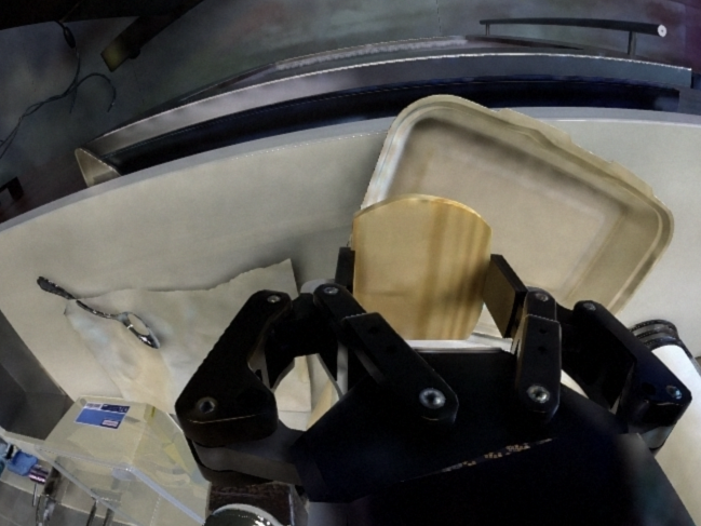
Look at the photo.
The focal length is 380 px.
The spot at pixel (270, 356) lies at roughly 12.6 centimetres from the camera.
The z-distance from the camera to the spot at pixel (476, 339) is 27.6 centimetres.
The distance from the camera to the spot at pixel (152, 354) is 35.8 centimetres.
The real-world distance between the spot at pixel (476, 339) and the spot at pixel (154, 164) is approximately 31.3 centimetres.
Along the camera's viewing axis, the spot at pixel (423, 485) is 4.3 centimetres out.
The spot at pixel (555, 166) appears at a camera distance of 24.0 centimetres.
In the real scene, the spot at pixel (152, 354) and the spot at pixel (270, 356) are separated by 30.2 centimetres, point to point.
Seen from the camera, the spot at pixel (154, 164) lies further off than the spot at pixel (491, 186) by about 4.9 centimetres.
